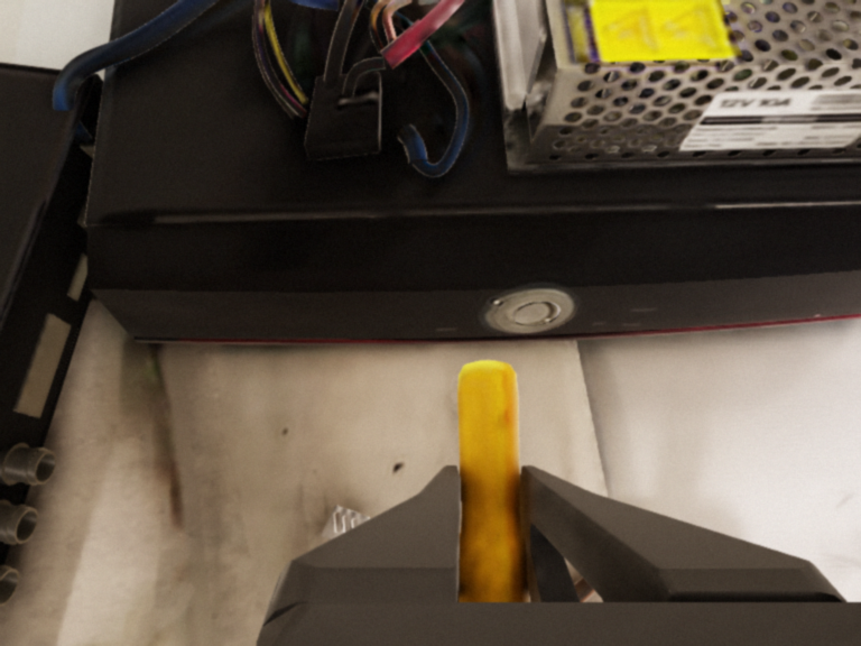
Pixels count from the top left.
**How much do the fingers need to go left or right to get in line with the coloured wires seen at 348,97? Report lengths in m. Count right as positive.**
-0.037

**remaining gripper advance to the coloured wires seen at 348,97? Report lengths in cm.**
6.2

